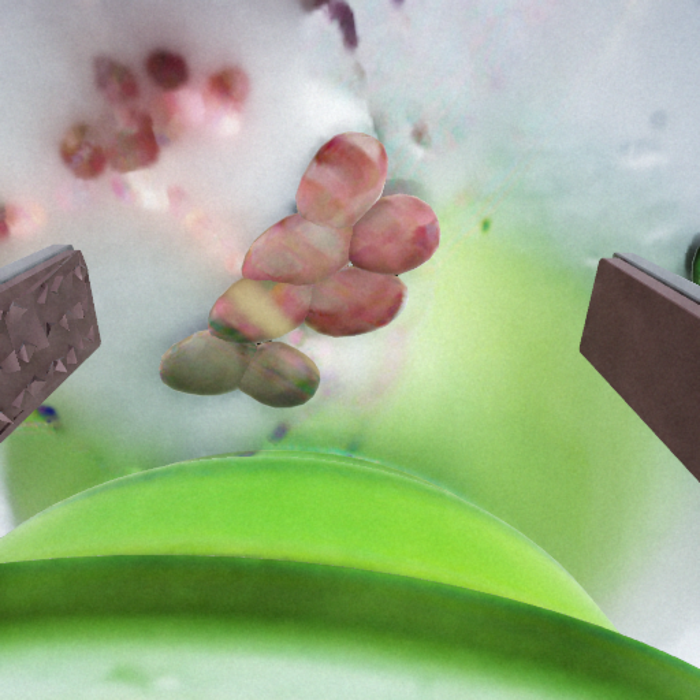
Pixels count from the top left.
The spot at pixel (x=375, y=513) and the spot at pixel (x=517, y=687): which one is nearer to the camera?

The spot at pixel (x=517, y=687)

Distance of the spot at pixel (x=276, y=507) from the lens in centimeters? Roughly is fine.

About 14 cm

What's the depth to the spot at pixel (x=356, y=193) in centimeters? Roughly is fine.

About 16 cm

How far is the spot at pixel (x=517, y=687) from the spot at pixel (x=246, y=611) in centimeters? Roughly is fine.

About 5 cm

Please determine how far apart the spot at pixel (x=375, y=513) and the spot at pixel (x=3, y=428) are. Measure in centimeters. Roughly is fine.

About 10 cm

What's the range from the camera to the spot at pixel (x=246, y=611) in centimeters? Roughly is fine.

About 8 cm

